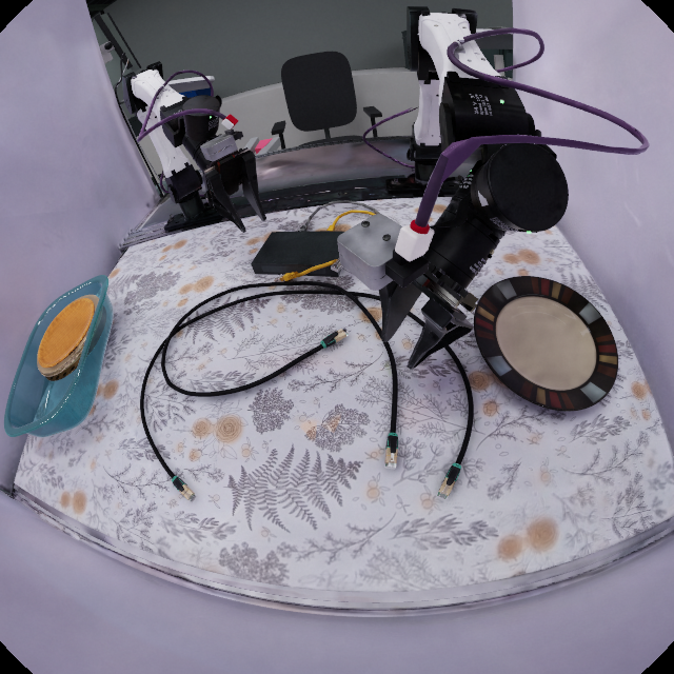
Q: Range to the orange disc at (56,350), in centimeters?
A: 45.2 centimetres
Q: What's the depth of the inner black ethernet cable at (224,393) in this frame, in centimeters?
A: 38.7 centimetres
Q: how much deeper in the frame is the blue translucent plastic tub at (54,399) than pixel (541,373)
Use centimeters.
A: 9.9 centimetres
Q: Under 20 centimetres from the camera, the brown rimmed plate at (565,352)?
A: no
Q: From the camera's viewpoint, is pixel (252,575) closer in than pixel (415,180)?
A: yes
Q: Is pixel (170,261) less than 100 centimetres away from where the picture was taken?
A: yes
